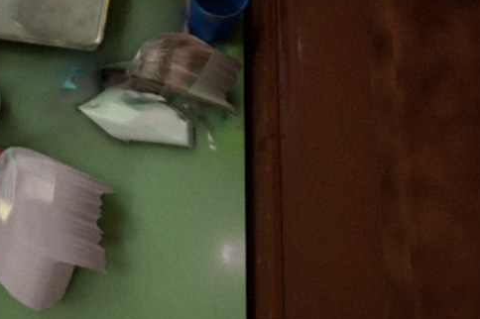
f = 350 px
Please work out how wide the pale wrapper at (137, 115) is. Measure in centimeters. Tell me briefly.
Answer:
Best guess: 7.0 centimetres.
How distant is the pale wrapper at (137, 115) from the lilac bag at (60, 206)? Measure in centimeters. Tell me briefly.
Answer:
Estimated: 16.2 centimetres.
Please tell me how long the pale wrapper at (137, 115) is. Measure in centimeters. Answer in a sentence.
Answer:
My estimate is 16.5 centimetres.
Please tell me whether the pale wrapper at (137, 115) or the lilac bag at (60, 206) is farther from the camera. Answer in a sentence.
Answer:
It's the pale wrapper.
